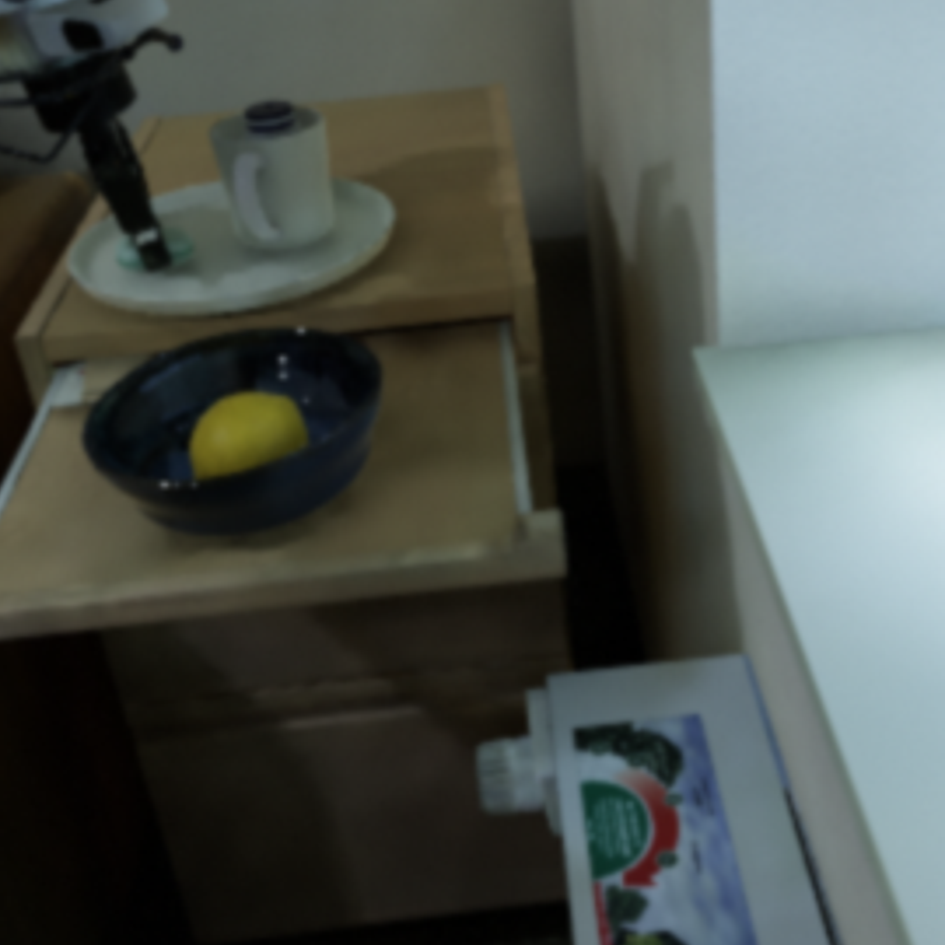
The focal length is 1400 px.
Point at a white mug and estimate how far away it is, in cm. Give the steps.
Location: (292, 183)
Edge pixels: (224, 183), (328, 173)
Apparent span = sqrt((328 - 224)^2 + (183 - 173)^2) = 104 px
True span ≈ 8.2 cm
Depth = focal length * true span / apparent span = 1400 * 8.2 / 104 = 110.4 cm
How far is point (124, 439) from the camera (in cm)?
89.8
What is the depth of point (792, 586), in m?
0.642
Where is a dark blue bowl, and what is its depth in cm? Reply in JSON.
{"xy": [323, 386], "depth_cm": 94.7}
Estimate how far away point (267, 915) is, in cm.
134.3
